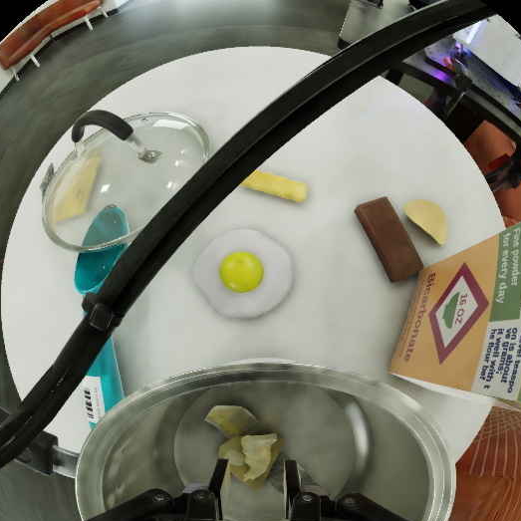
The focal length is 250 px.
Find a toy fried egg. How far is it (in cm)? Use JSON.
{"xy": [248, 288], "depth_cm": 17.2}
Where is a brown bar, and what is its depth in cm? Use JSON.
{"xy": [386, 239], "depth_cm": 17.7}
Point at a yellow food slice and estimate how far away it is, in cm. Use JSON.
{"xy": [437, 222], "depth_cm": 18.2}
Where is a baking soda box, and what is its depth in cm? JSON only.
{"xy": [497, 344], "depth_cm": 7.7}
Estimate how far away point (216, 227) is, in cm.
18.8
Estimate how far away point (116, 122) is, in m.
0.124
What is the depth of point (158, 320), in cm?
17.7
